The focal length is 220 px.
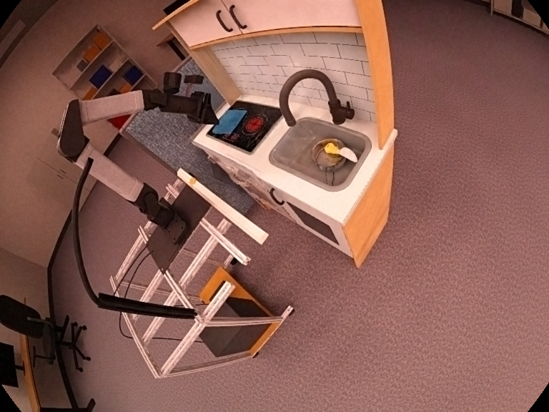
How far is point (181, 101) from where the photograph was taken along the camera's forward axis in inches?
22.66

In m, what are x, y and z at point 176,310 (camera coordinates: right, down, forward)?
(-0.219, 0.233, 0.431)

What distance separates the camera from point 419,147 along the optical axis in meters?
1.08

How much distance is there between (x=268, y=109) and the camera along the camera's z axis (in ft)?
2.30

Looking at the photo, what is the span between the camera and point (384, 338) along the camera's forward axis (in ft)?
2.58

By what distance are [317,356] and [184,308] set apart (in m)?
0.73

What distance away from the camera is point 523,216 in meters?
0.65

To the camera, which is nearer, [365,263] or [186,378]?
[365,263]

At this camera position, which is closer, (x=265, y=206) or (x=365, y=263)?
(x=365, y=263)

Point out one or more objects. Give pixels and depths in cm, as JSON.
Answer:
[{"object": "tap spout", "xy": [293, 79], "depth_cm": 42.1}, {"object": "toy knife", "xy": [347, 153], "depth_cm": 54.4}, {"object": "blue napkin", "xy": [224, 127], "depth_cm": 73.9}, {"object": "silver metal pot", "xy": [321, 154], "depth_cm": 62.0}]

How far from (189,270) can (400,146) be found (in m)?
1.23

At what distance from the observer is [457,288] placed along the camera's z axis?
28.58 inches

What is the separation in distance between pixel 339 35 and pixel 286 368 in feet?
4.09

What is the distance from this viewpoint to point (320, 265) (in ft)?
3.47

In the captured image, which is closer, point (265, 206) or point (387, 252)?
point (387, 252)

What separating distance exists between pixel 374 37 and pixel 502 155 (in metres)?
1.31

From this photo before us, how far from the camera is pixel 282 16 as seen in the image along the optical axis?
0.31m

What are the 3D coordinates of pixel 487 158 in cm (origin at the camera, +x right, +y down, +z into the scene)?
(122.7, -27.3, 85.8)
